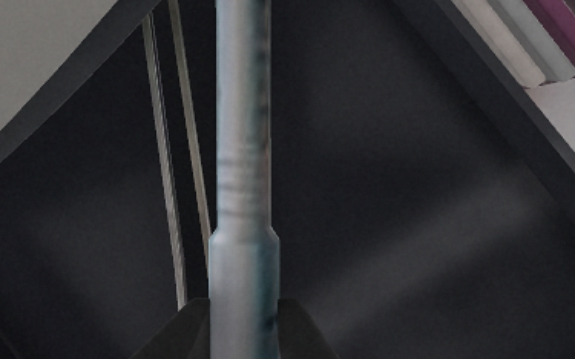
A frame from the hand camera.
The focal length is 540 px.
[request] Would you say the point at (181, 243) sits under 20 centimetres away from the camera? True or false?
[reply] True.
[request] Which object has the greater depth, the point at (105, 29) or the point at (428, 295)?
[reply] The point at (428, 295).
[request] Estimate depth: the point at (17, 249). Roughly is fine. Don't use digits.
[reply] Twelve centimetres.
[request] Report the point-to-point distance between the point at (428, 295) and the point at (181, 243). Roughly is fine. Don't use digits.
[reply] Five centimetres.
[request] I'd like to know the distance between the metal tweezers at (154, 74) and the point at (440, 181). Roughly is fine. Don't use digits.
[reply] Six centimetres.
[request] Now find how far the point at (347, 287) is from the point at (17, 249). Roughly is fine. Don't use digits.
[reply] Seven centimetres.
